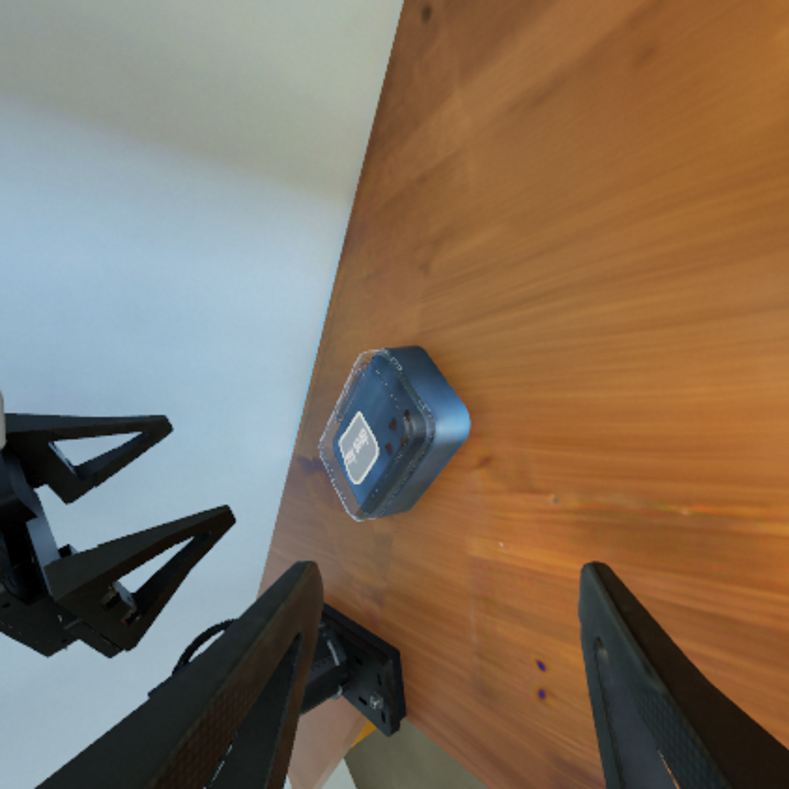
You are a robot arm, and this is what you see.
Question: how wide the dark blue soap box is? A rough figure will do.
Answer: 9 centimetres

